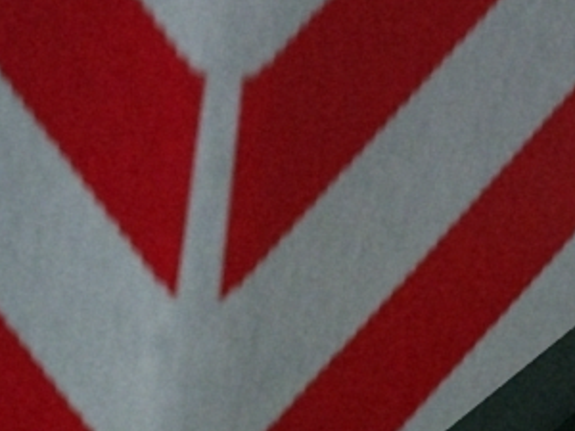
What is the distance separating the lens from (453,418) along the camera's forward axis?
0.736 meters

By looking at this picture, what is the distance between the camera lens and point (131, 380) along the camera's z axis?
62.1cm

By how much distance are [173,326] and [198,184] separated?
4.5 centimetres

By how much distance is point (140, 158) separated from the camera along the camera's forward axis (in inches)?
23.11

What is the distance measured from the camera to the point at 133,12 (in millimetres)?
570

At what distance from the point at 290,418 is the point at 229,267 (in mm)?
76

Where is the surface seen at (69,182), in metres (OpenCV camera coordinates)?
(-0.058, -0.009, 0.609)

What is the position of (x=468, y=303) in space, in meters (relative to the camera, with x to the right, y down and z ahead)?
(0.057, 0.028, 0.708)

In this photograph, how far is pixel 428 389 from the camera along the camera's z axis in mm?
713

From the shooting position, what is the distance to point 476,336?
0.722m

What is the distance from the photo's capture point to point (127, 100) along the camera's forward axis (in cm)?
58.3

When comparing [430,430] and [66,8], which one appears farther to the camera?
[430,430]

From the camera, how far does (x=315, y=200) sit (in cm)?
61.2

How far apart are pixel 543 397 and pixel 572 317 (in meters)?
0.033

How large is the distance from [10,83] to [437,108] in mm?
120

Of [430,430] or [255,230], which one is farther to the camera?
[430,430]

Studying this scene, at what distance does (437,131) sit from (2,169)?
0.403 ft

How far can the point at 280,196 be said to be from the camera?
0.598m

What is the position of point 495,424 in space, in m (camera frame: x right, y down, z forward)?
(0.071, 0.071, 0.765)

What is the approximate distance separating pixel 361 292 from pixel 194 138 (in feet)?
0.329
